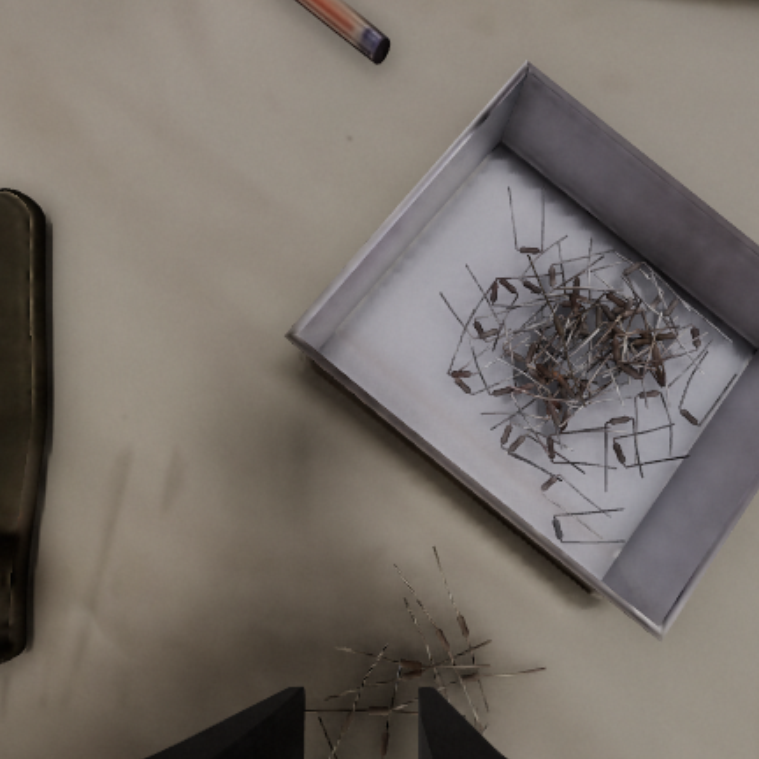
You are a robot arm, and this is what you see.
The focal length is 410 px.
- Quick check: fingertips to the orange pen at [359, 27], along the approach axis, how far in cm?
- 6.1 cm forward.
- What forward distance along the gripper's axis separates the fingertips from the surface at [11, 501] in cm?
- Approx. 5.9 cm.
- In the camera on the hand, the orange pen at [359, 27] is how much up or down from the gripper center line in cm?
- Estimate: 19.6 cm up.
